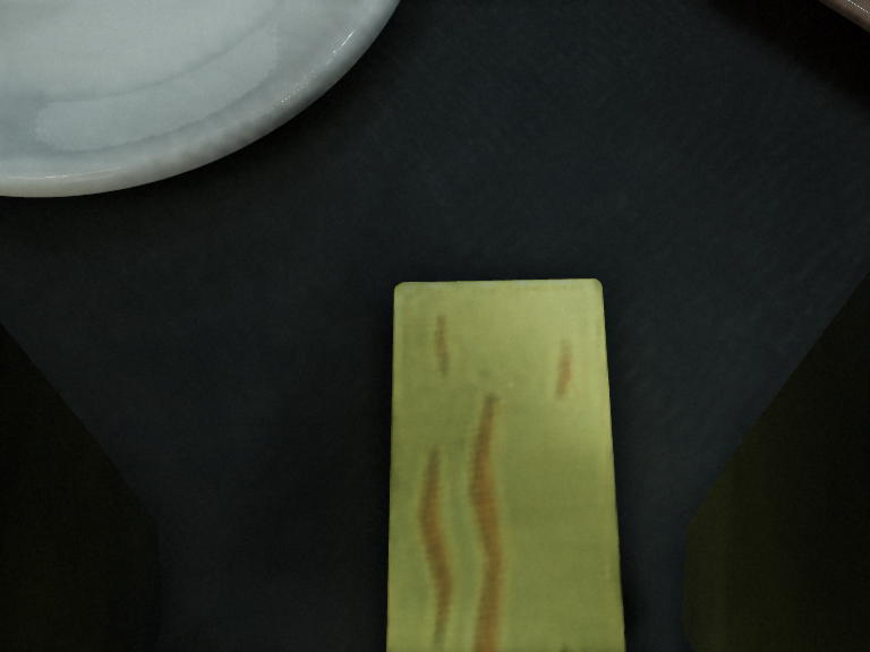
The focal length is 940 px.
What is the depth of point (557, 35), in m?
0.138
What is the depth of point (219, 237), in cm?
12.9
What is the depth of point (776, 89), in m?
0.133
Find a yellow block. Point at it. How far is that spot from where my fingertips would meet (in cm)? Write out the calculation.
Where the fingertips would meet: pixel (422, 572), depth ~ 9.8 cm
Yellow block: pixel (479, 471), depth ~ 10.5 cm
Forward = object depth - fingertip depth = 10.5 - 9.8 = 0.7 cm
Right of the fingertips ~ 0.6 cm
Down from the fingertips ~ -1.0 cm
Straight-line distance = sqrt(forward**2 + right**2 + down**2) = sqrt(0.7**2 + 0.6**2 + (-1.0)**2) = 1.4 cm
